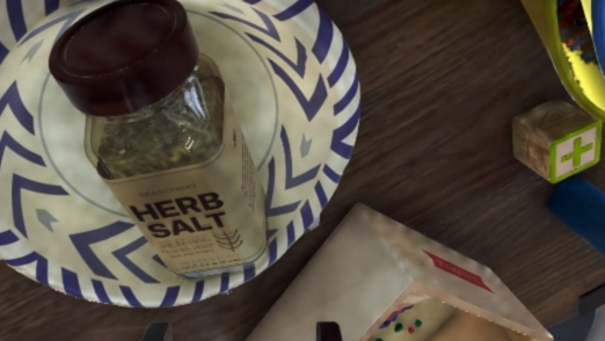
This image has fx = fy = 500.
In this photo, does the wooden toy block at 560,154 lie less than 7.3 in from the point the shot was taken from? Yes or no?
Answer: no
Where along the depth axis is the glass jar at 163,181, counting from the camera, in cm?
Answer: around 15.9 cm
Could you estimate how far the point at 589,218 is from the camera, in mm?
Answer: around 302 mm
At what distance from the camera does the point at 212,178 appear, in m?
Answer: around 0.160 m
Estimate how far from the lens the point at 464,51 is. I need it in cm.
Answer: around 24.8 cm
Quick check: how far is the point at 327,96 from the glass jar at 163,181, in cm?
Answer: around 7.2 cm
